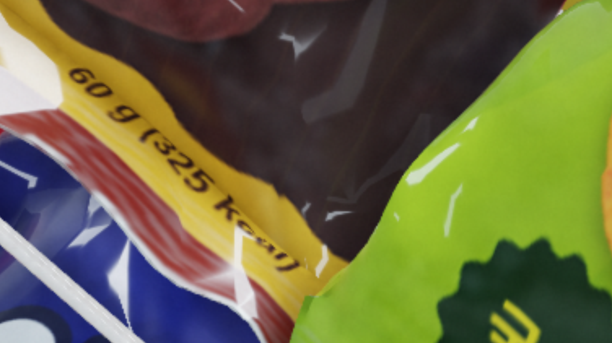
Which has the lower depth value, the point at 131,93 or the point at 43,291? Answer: The point at 131,93.
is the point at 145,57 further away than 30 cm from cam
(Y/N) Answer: Y.
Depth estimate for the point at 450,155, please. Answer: 39.4 cm.
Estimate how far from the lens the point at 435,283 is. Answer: 39.3 cm.
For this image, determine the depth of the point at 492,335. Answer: 38.8 cm.
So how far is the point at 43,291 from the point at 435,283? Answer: 16.7 cm.
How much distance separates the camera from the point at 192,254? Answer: 41.9 cm.
